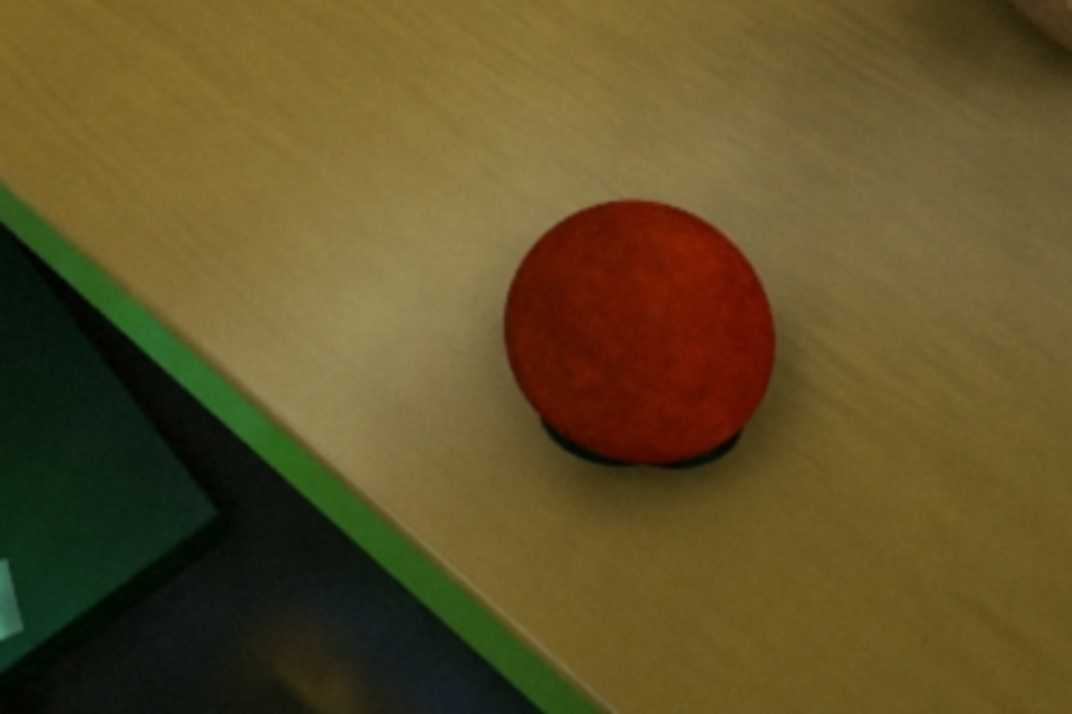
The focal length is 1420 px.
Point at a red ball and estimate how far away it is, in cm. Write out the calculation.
Location: (655, 372)
Edge pixels: (504, 333), (774, 333)
Size in pixels = 774 − 504 = 270 px
Physical size ≈ 4.6 cm
Distance from the camera = focal length × physical size ÷ size in pixels = 1420 × 4.6 ÷ 270 = 24.2 cm
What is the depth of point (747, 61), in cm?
31.2
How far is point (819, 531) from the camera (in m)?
0.246
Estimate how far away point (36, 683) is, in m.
0.378
